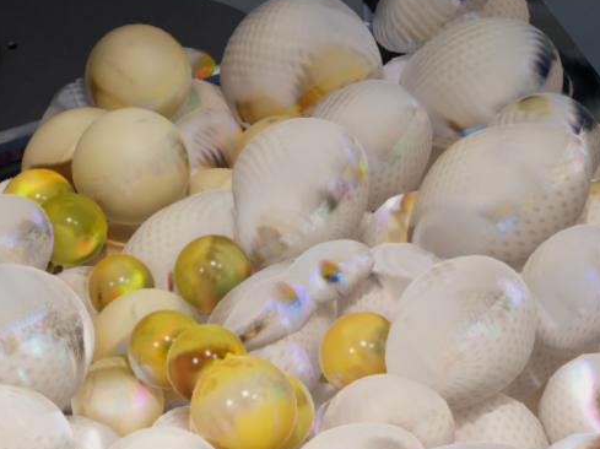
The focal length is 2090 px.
1. So how far away from us is the mandarin at pixel (236, 396) in this picture in feet? Tell me briefly.
Around 3.9 feet.
2. What's the distance to the point at (493, 238) from the camera position in feet? Tell me briefly.
Somewhere near 4.6 feet.
3. If I'm looking through this camera, how far away is the bare pear at pixel (111, 160) in feet? Tell me briefly.
Estimated at 4.8 feet.
4. Which has more distance from the camera: the point at (268, 377) or the white foam sleeve at pixel (411, 15)? Tell me briefly.
The white foam sleeve at pixel (411, 15), by depth.
5. how far is the point at (493, 238) from the bare pear at pixel (111, 160) in real life
(Unit: feet) Tell me briefly.
Close to 0.9 feet.
